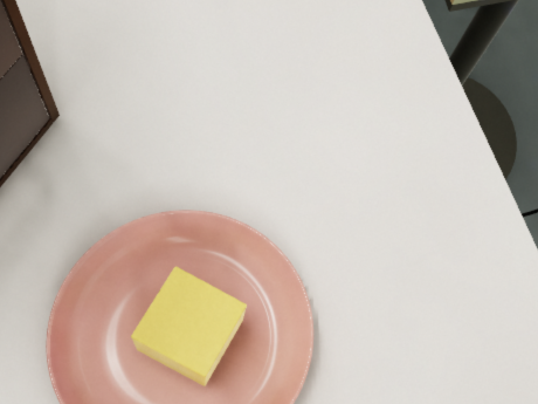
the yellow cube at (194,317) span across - 7 cm.
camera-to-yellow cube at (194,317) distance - 58 cm.
